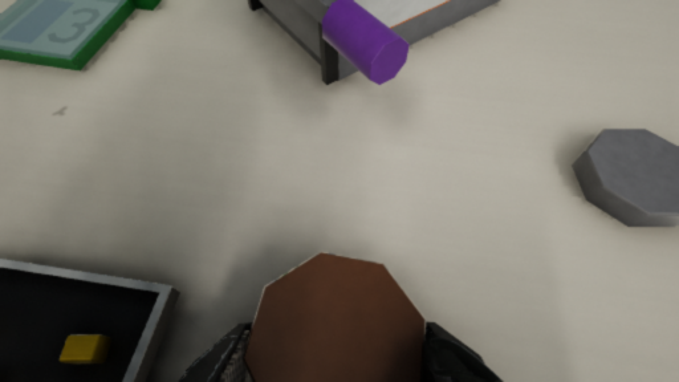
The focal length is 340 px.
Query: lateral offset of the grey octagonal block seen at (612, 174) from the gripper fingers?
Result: Right by 113 millimetres.
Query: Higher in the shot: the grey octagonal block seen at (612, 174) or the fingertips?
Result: The grey octagonal block seen at (612, 174).
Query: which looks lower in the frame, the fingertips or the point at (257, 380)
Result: The point at (257, 380).
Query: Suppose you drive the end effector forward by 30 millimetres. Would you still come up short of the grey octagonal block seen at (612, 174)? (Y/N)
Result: Y.
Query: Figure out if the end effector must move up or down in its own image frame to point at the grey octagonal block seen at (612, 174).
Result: Up.
